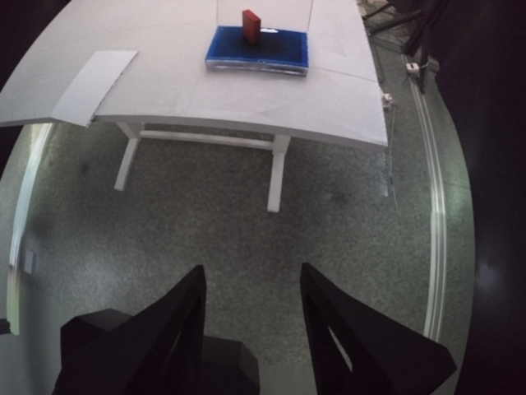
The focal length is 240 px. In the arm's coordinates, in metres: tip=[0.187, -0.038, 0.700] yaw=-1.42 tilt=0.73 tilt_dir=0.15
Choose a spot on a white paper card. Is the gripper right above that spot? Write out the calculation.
White paper card: at (94, 76)
Where the gripper would land: (252, 265)
Offset right in the image: about -0.247 m
Offset up in the image: about 0.270 m
Image right, in the arm's axes = (cos(yaw), sin(yaw)) = (cos(-1.42), sin(-1.42)) = (0.150, -0.989)
Image up, in the arm's axes = (-sin(yaw), cos(yaw)) = (0.989, 0.150)
Move = offset right * image right + offset up * image up = -0.247 * (0.150, -0.989) + 0.270 * (0.989, 0.150) = (0.230, 0.285) m
Goal = tip + move = (0.187, -0.038) + (0.230, 0.285) = (0.417, 0.247) m
Distance to move = sqrt(0.230^2 + 0.285^2) = 0.366 m
Lined up (within 0.02 m)? 0.366 >= 0.02, so no
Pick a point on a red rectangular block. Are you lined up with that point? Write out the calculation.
Red rectangular block: at (253, 33)
Where the gripper would land: (252, 265)
Offset right in the image: about 0.003 m
Offset up in the image: about 0.276 m
Image right, in the arm's axes = (cos(yaw), sin(yaw)) = (cos(-1.42), sin(-1.42)) = (0.150, -0.989)
Image up, in the arm's axes = (-sin(yaw), cos(yaw)) = (0.989, 0.150)
Move = offset right * image right + offset up * image up = 0.003 * (0.150, -0.989) + 0.276 * (0.989, 0.150) = (0.273, 0.038) m
Goal = tip + move = (0.187, -0.038) + (0.273, 0.038) = (0.460, 0.000) m
Distance to move = sqrt(0.273^2 + 0.038^2) = 0.276 m
Lined up (within 0.02 m)? 0.276 >= 0.02, so no
